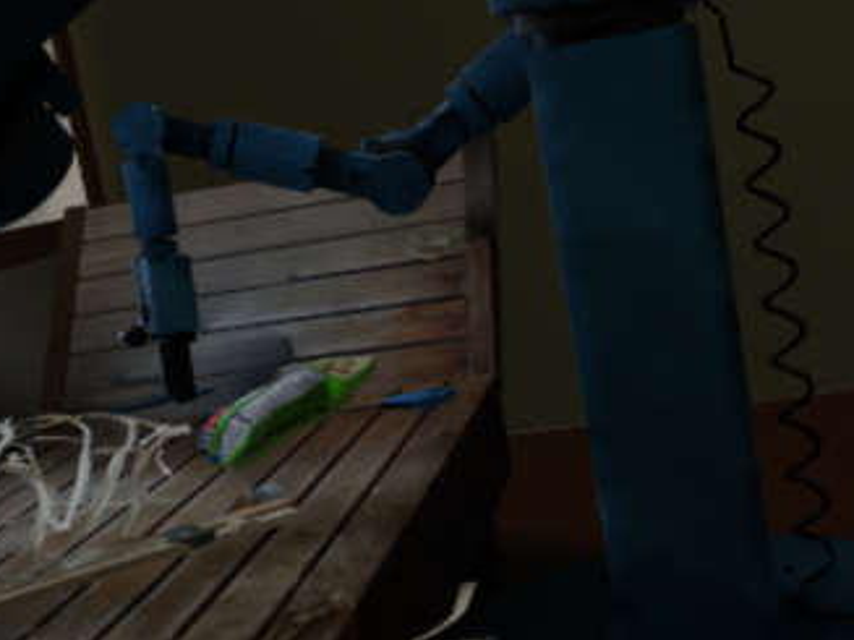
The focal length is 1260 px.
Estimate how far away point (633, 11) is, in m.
1.019
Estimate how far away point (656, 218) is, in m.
1.051
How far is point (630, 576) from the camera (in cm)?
111.0
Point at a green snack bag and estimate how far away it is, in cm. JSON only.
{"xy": [262, 421], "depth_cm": 122.7}
